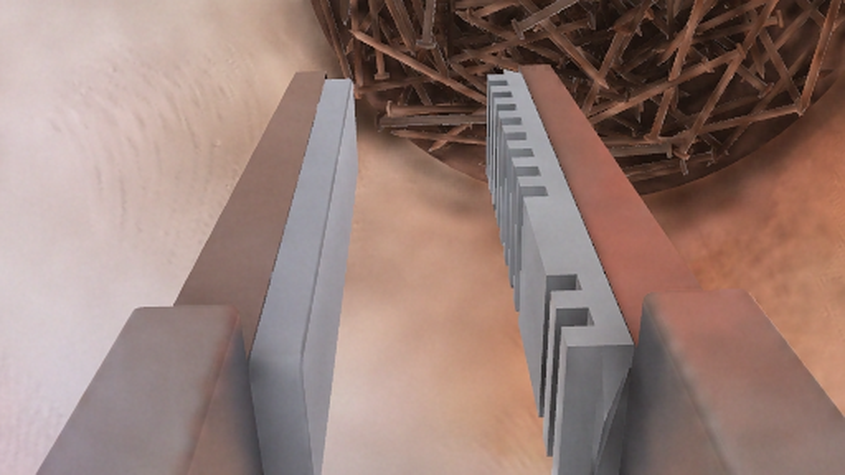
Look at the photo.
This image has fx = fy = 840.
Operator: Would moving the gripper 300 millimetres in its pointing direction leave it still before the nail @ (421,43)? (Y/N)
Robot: N
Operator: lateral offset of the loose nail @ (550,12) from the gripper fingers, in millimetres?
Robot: 41 millimetres right
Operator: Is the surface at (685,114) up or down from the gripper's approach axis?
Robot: Down
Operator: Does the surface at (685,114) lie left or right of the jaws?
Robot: Right
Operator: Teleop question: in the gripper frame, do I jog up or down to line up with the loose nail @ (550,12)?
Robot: Down
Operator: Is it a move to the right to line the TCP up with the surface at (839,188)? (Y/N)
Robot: Y
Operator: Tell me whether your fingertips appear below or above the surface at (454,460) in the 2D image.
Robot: Above
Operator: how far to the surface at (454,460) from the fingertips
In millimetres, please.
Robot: 137 millimetres
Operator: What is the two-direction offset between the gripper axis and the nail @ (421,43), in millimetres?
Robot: 3 millimetres right, 36 millimetres down
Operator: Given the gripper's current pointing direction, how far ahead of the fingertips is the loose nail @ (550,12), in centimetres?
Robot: 16 centimetres
